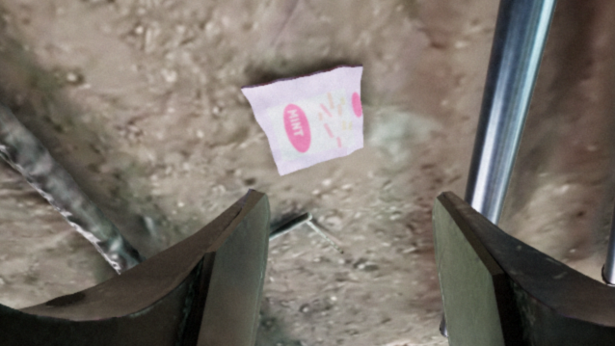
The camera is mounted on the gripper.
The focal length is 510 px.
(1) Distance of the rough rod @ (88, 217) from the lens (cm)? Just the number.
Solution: 26.4
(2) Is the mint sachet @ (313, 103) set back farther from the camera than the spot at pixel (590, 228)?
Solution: nope
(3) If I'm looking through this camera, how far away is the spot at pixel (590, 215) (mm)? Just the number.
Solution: 262
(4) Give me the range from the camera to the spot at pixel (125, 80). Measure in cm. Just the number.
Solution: 22.6
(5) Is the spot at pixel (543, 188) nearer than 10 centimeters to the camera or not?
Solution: nope
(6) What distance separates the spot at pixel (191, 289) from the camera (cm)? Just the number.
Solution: 9.0
